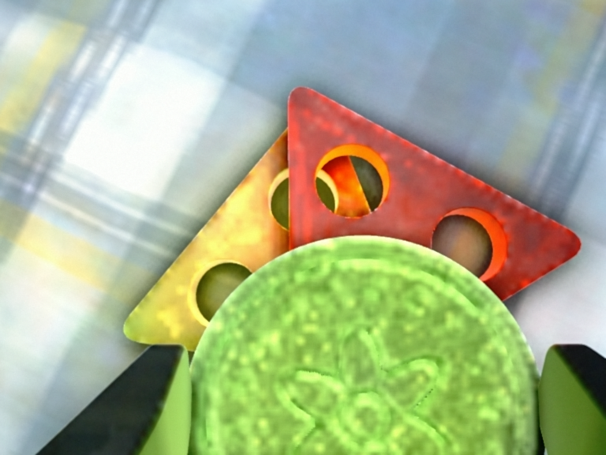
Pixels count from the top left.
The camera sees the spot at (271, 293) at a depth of 3.2 in.
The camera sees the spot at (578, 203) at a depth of 4.8 in.
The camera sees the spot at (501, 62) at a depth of 5.0 in.
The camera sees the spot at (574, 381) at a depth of 2.7 in.
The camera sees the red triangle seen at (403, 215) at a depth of 4.2 in.
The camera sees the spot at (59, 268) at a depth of 4.8 in.
